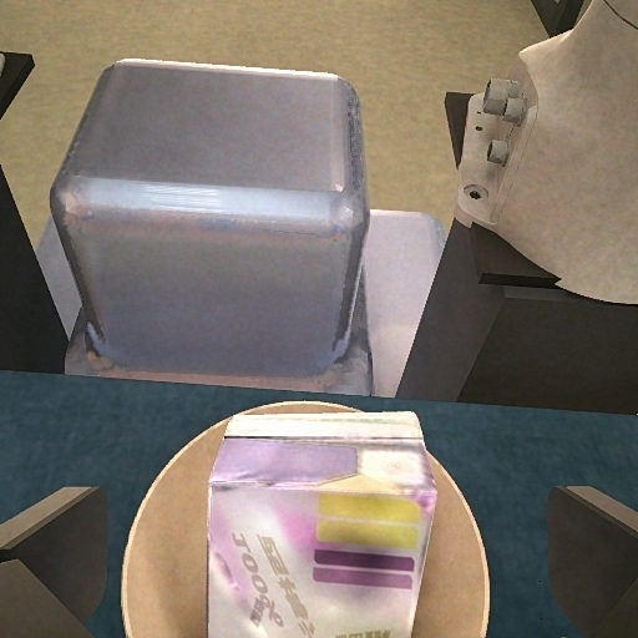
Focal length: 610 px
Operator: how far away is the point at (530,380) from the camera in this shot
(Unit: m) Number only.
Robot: 0.432
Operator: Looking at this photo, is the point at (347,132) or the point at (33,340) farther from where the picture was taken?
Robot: point at (33,340)
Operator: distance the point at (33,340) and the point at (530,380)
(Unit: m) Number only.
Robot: 0.429
